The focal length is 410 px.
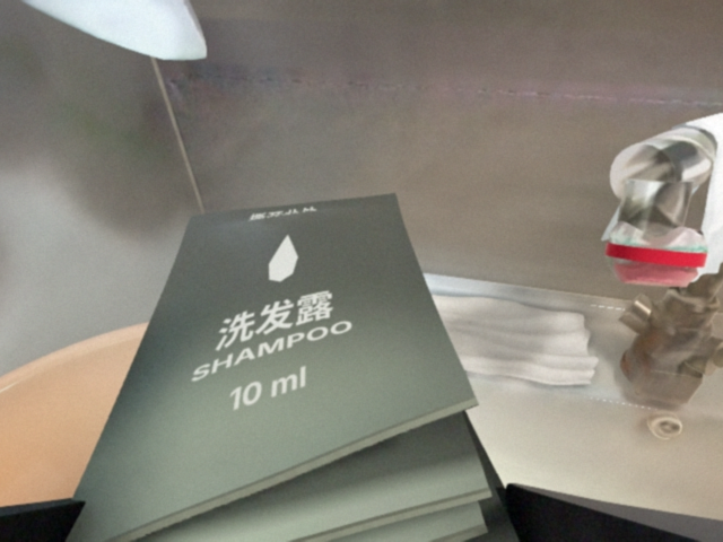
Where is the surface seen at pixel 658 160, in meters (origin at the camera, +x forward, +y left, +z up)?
(0.171, -0.130, 0.048)

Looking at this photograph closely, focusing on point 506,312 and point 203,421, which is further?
point 506,312

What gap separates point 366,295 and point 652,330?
34.7 cm

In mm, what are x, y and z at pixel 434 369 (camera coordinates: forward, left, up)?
(64, -12, -16)

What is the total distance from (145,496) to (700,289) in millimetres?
372

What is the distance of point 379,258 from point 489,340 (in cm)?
33.1

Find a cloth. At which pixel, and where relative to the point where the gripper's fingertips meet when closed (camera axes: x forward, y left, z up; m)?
(532, 350), offset (0.289, -0.169, -0.021)

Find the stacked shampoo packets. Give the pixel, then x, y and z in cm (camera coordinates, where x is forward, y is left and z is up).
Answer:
(324,369), at (7.0, 0.6, -1.7)

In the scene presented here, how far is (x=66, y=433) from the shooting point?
11.63 inches

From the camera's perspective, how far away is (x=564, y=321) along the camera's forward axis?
407 millimetres

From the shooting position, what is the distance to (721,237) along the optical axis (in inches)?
7.98

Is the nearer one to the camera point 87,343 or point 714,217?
point 714,217

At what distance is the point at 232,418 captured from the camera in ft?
0.225

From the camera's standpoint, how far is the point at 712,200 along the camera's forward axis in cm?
18.6

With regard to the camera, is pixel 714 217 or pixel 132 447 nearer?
pixel 132 447

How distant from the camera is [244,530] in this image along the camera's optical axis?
0.071m

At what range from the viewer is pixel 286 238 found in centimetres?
10.6

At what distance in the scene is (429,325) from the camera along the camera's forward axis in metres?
0.073

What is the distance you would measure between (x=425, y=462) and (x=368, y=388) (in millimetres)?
20
